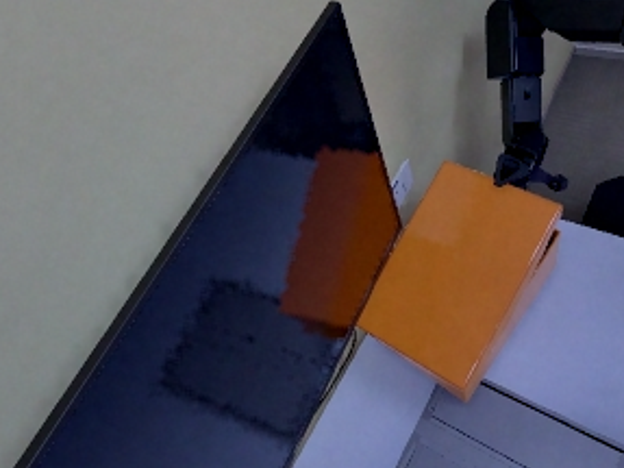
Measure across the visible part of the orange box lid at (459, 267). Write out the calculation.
Physical size ≈ 38.1 cm
Edge pixels: (413, 360), (499, 187)
Size in pixels = √((499 - 413)² + (360 - 187)²) = 193 px
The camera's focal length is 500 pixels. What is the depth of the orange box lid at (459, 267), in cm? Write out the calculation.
Depth = focal length × physical size / size in pixels = 500 × 38.1 / 193 = 98.7 cm
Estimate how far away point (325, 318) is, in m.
0.794
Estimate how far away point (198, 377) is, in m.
0.539
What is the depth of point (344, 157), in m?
0.700
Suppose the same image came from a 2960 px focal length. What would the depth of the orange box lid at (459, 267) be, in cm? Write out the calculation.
Depth = focal length × physical size / size in pixels = 2960 × 38.1 / 193 = 584.3 cm
